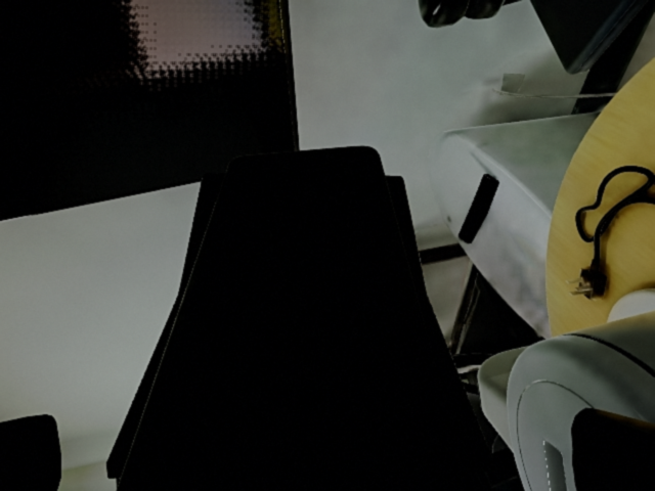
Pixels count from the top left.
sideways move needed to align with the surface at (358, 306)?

0.8cm right

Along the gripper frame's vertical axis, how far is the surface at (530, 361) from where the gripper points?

4.0cm down

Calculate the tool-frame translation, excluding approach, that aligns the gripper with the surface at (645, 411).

10.5cm right, 2.9cm down

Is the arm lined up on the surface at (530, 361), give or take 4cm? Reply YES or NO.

NO

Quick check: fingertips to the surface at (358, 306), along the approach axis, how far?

about 0.9cm

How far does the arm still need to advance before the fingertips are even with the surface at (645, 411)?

about 5.8cm

